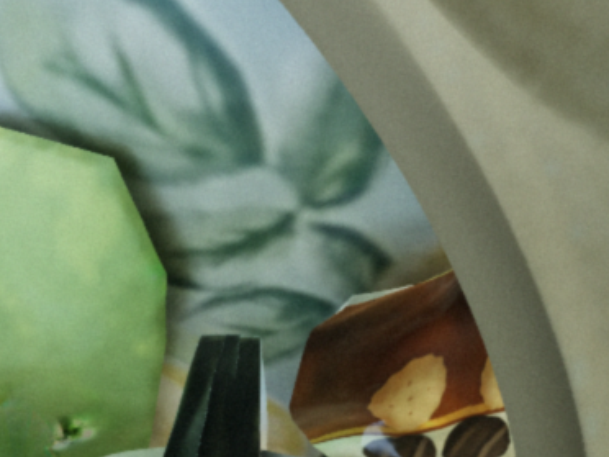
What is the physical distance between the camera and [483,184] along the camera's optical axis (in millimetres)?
29

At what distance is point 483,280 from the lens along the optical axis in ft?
0.063

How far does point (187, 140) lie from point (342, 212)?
3.0 centimetres

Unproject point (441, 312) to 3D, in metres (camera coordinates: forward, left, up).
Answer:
(0.075, -0.025, -0.014)

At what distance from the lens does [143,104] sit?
67 millimetres

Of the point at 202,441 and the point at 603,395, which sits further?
the point at 202,441

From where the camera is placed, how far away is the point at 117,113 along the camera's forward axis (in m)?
0.068

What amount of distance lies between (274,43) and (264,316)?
0.056 meters

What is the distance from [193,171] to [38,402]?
7.1 cm

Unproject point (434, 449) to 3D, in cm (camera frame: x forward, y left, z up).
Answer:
(8.7, -3.0, -4.9)

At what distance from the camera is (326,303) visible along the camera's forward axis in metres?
0.092

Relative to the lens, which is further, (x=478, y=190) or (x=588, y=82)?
(x=588, y=82)

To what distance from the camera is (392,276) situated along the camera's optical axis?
0.292 ft

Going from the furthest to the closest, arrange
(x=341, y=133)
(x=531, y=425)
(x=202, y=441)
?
(x=341, y=133) > (x=202, y=441) > (x=531, y=425)

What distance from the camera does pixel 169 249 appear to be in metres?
0.082

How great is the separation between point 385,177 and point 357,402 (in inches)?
1.63

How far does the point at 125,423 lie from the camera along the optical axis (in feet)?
0.343

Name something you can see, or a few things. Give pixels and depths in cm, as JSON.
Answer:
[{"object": "green rag", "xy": [15, 339], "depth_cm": 8.0}]
